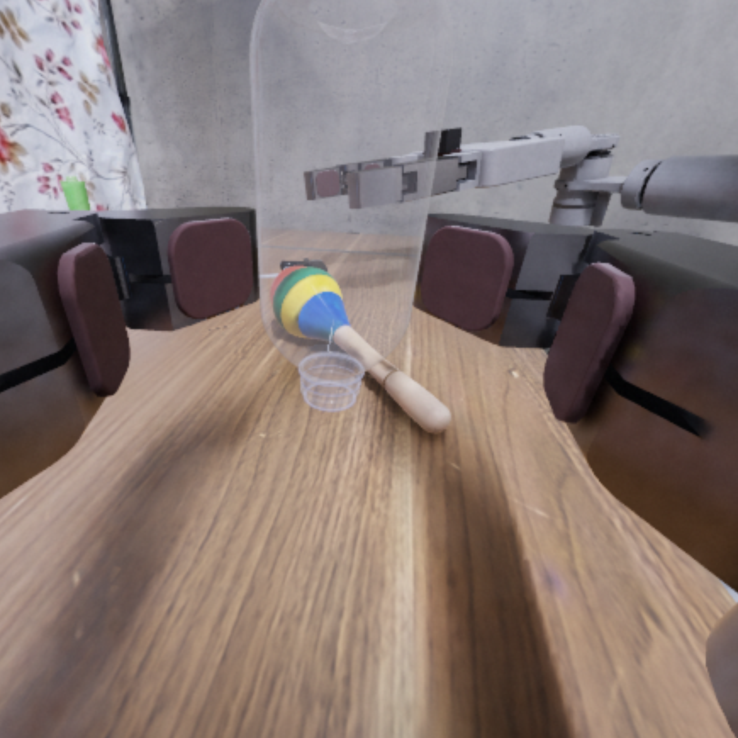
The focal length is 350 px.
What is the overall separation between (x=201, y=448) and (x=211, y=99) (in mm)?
892

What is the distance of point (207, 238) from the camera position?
0.312 ft

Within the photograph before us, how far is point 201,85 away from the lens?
68.4cm

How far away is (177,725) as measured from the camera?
8.8 centimetres

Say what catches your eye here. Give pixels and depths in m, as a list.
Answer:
- colourful maraca [392, 382]: 0.212 m
- clear bottle [369, 192]: 0.093 m

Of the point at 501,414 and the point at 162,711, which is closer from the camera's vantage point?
the point at 162,711

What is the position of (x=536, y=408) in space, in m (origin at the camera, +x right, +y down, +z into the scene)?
(0.096, 0.022, 0.239)

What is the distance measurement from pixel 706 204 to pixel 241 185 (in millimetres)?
824

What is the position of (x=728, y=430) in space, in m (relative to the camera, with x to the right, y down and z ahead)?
(0.043, 0.007, 0.053)

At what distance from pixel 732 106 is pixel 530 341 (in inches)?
36.70

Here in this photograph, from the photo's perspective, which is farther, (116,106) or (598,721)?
(116,106)

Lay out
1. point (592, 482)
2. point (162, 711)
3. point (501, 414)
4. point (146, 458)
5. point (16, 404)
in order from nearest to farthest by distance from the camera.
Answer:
1. point (16, 404)
2. point (162, 711)
3. point (146, 458)
4. point (592, 482)
5. point (501, 414)

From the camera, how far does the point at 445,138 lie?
0.417 meters

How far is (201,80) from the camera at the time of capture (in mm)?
679

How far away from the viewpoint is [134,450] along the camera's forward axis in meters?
0.161

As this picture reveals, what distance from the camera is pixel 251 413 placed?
19.8cm

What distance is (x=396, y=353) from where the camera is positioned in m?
0.285

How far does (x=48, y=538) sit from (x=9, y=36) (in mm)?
806
